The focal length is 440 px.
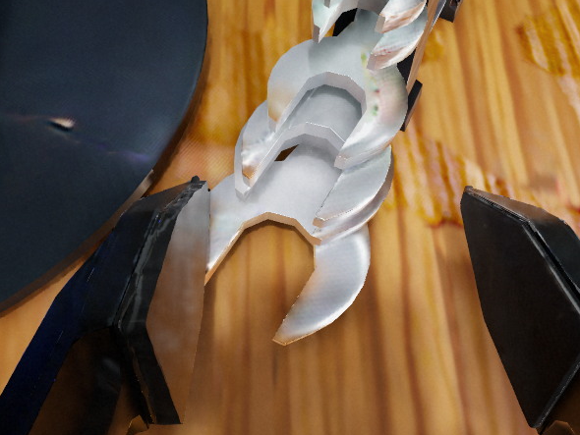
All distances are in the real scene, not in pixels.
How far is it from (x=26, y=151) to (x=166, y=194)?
48mm

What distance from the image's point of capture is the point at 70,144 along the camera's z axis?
115 millimetres

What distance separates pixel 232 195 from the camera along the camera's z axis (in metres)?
0.11

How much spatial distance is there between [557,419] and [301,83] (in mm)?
79

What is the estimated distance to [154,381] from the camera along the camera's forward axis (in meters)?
0.07

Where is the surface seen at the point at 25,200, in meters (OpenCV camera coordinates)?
(-0.066, -0.004, 0.110)

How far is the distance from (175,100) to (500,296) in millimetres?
97

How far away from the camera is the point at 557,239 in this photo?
2.94 inches

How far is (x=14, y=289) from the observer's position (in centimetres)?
10.5

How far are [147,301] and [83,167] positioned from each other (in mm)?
66

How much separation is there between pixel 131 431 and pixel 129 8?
0.383 ft

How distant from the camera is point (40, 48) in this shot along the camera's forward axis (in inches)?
4.87

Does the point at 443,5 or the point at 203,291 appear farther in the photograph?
the point at 443,5

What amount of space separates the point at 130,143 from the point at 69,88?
0.02 metres

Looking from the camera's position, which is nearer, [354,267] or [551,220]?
[551,220]

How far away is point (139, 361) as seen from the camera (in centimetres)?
6.6

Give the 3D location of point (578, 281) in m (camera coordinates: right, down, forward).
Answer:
(0.044, 0.010, 0.067)

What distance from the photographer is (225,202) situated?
0.368 feet

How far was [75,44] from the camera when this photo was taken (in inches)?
4.93

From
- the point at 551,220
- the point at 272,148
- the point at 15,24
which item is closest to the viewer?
the point at 551,220

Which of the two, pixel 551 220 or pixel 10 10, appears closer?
pixel 551 220

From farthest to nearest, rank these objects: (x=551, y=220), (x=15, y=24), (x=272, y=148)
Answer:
(x=15, y=24) → (x=272, y=148) → (x=551, y=220)

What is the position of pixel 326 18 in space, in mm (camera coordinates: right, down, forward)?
(7, -39, 84)
